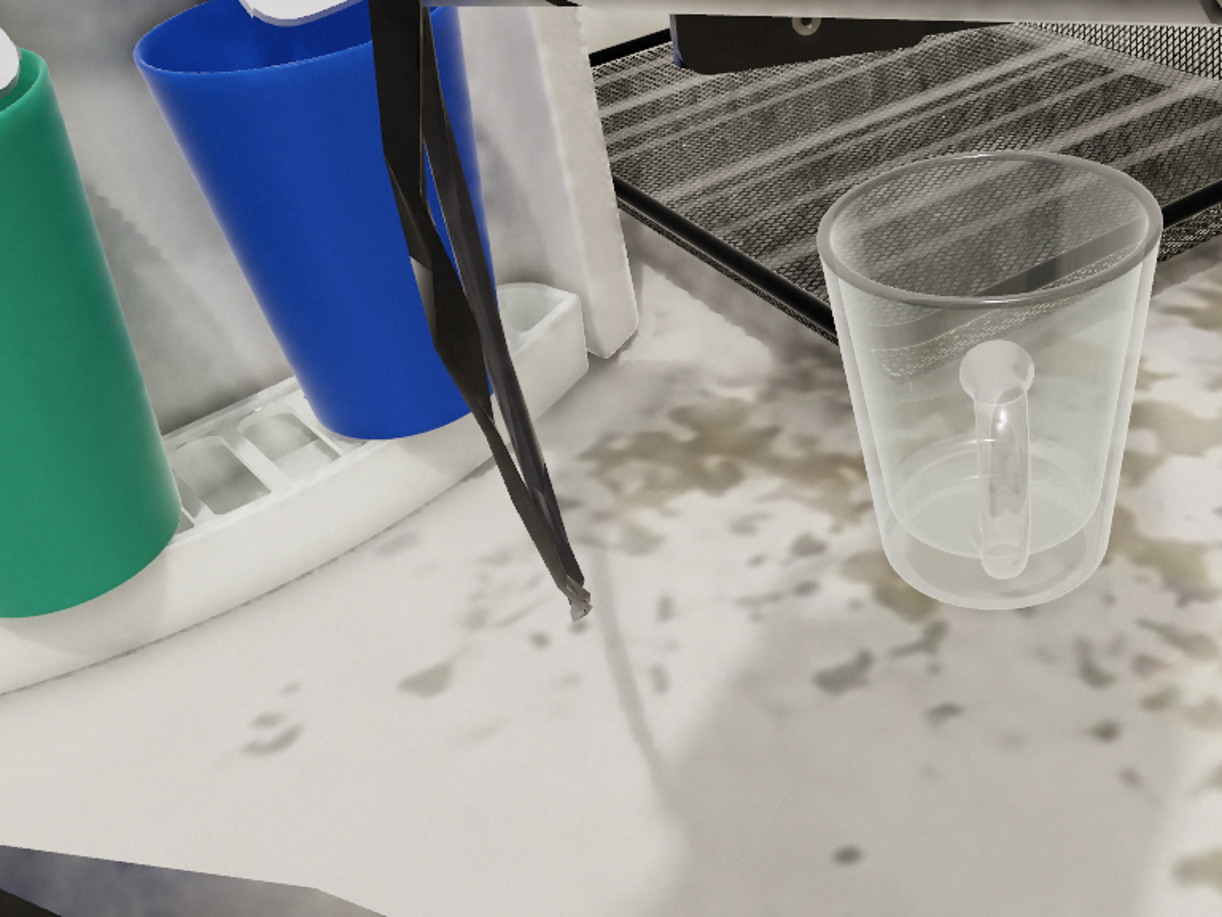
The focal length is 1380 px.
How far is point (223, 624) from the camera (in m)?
0.36
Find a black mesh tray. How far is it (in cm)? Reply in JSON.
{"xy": [697, 244], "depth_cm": 43.1}
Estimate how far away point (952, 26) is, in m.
0.26
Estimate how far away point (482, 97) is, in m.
0.41
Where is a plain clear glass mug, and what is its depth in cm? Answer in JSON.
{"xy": [1049, 308], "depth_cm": 26.8}
